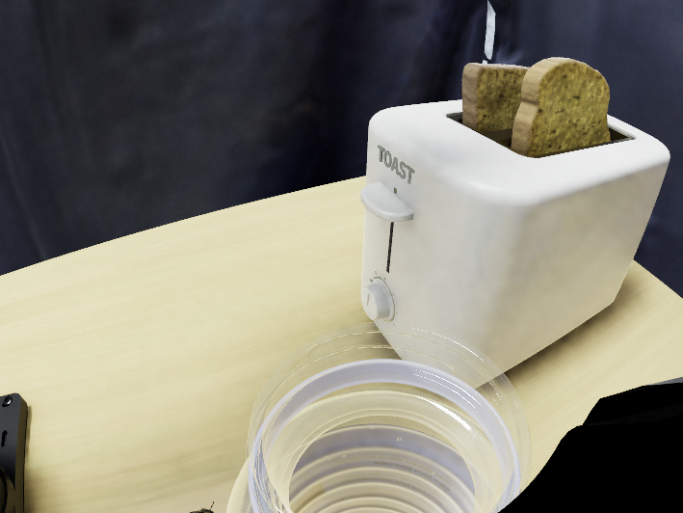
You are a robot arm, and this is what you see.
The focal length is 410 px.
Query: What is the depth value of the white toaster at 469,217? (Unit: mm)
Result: 189mm
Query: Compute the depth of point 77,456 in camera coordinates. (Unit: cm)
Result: 23cm
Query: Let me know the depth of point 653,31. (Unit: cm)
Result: 39cm
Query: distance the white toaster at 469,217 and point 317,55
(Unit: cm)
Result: 55cm
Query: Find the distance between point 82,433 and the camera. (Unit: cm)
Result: 25cm
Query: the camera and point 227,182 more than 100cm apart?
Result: nope
